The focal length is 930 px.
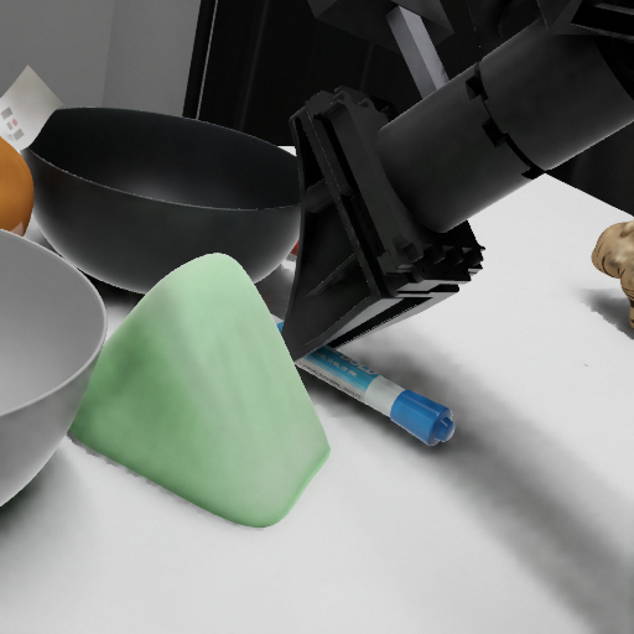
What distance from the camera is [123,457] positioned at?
0.37 meters

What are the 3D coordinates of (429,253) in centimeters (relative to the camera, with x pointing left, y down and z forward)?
(-5.1, -2.9, 42.2)

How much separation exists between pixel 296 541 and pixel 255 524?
0.02 metres

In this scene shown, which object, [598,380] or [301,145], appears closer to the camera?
[301,145]

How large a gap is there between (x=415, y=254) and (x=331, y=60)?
1336 millimetres

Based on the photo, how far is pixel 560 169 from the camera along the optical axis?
1293 millimetres

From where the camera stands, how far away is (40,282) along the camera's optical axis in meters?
0.37

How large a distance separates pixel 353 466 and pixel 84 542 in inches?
5.03

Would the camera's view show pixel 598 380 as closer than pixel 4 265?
No

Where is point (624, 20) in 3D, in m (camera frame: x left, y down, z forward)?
(-0.117, -0.112, 0.354)

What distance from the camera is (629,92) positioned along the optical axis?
14.47 inches

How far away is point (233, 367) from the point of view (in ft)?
1.19

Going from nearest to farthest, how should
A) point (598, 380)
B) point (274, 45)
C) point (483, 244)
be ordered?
point (598, 380)
point (483, 244)
point (274, 45)

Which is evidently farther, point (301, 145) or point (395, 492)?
point (301, 145)

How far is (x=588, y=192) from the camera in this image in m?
1.22

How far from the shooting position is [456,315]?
592 millimetres

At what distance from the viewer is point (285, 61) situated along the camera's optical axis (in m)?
1.77

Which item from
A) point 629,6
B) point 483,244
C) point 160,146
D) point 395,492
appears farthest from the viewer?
point 483,244

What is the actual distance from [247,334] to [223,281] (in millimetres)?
23

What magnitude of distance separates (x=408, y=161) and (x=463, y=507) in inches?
5.94

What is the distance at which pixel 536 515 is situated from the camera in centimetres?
40.5

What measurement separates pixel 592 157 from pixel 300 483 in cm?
94.6

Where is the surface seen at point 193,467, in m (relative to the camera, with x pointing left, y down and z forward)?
(0.047, 0.057, 0.353)
